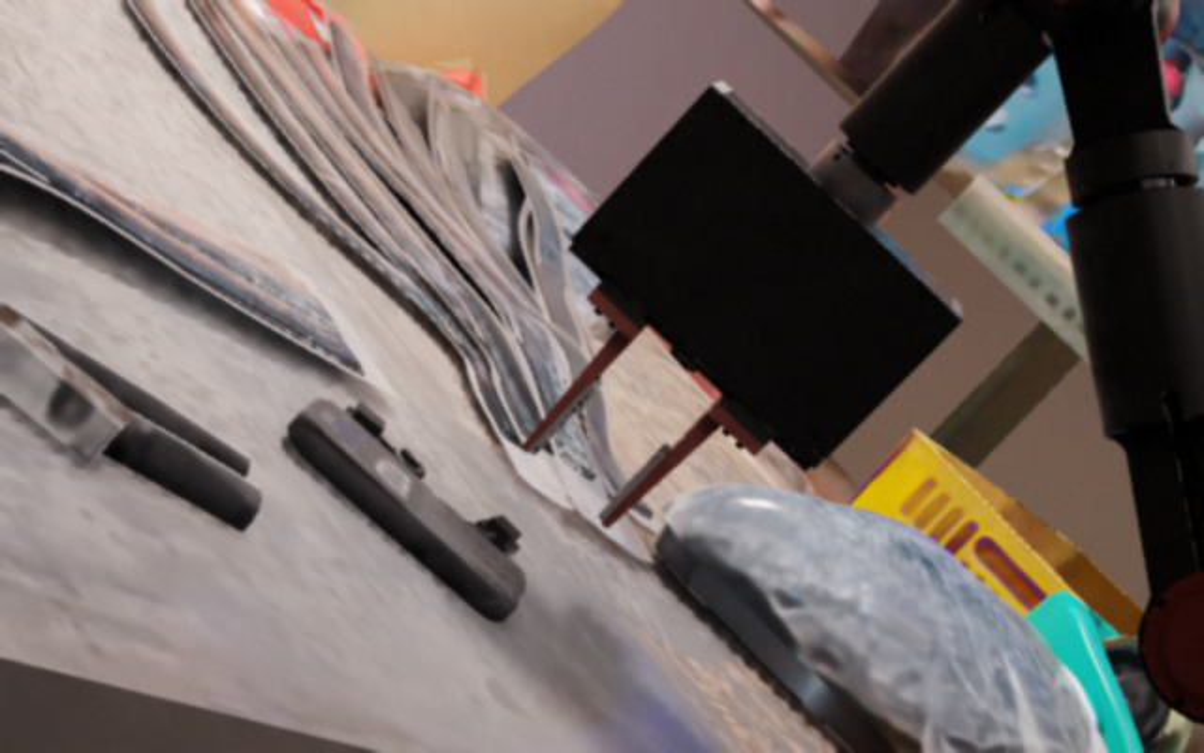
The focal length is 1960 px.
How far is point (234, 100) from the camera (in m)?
1.195
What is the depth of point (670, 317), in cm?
81.2
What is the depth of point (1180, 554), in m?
0.766
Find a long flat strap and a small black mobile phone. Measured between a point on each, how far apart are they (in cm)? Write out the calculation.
Long flat strap: pixel (209, 272), depth ≈ 80.6 cm
Small black mobile phone: pixel (335, 447), depth ≈ 74.5 cm
Gap in the image plane ≈ 9.2 cm
Depth gap = 80.6 - 74.5 = 6.1 cm
Straight-line distance = √(gap in the image plane² + depth gap²) = √(9.2² + 6.1²) = 11.0 cm
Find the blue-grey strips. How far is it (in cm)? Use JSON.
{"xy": [322, 83], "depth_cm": 139.0}
